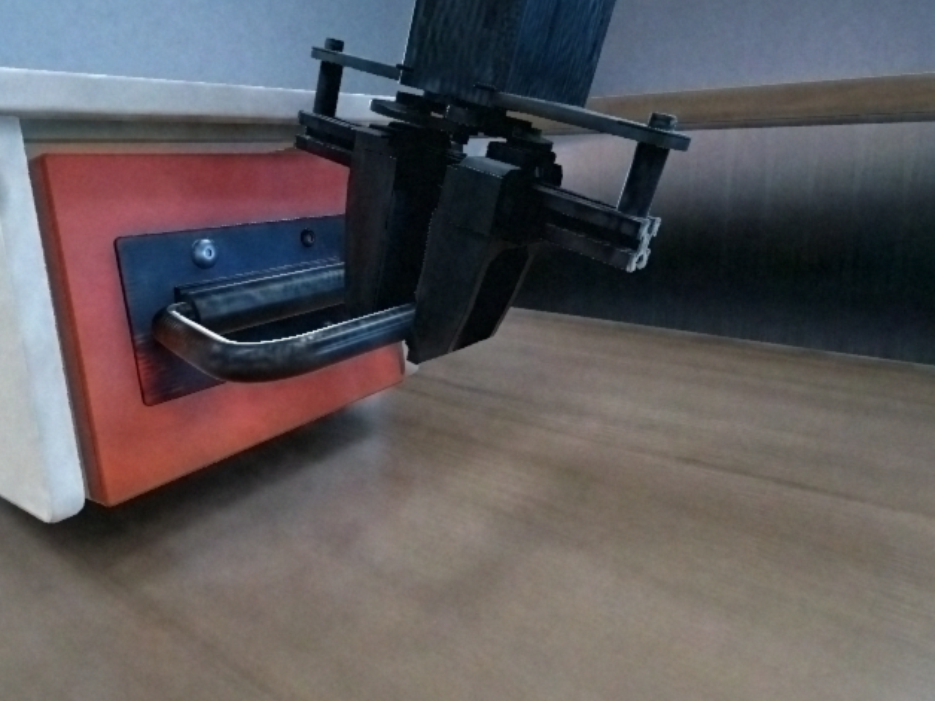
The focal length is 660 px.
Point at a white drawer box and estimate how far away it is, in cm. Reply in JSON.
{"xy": [177, 298], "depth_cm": 17.5}
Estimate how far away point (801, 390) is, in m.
0.278
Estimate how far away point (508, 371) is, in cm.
31.1
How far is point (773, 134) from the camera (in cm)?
44.4
